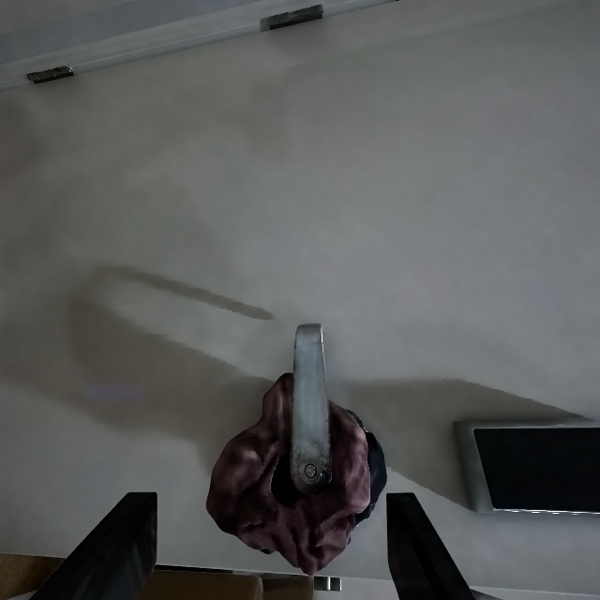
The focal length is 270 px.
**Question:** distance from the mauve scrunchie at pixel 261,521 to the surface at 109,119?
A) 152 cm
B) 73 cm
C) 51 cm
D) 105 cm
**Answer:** B) 73 cm

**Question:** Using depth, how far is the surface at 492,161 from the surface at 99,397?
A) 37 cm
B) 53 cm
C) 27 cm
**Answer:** B) 53 cm

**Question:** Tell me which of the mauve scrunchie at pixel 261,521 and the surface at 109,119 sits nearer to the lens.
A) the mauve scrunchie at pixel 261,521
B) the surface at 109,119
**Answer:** A) the mauve scrunchie at pixel 261,521

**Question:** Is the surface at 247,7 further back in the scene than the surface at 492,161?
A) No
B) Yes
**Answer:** B) Yes

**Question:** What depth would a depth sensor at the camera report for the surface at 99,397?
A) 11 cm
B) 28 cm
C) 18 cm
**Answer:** B) 28 cm

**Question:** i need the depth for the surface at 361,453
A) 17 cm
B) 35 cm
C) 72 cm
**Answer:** A) 17 cm

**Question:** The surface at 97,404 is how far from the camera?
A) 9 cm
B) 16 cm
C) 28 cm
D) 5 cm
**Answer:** C) 28 cm

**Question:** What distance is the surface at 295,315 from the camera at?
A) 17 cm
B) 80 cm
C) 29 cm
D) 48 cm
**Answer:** C) 29 cm

